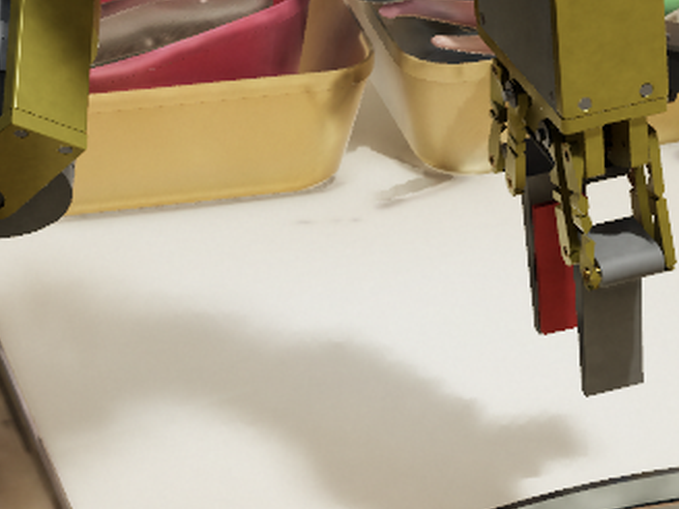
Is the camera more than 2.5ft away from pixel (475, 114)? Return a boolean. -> true
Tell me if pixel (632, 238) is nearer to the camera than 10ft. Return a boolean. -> true
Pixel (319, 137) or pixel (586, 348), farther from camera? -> pixel (319, 137)
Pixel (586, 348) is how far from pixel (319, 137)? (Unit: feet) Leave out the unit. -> 1.1
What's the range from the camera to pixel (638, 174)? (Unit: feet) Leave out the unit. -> 4.3
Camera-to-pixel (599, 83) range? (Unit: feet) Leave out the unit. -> 4.1
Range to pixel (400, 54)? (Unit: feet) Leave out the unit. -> 5.4
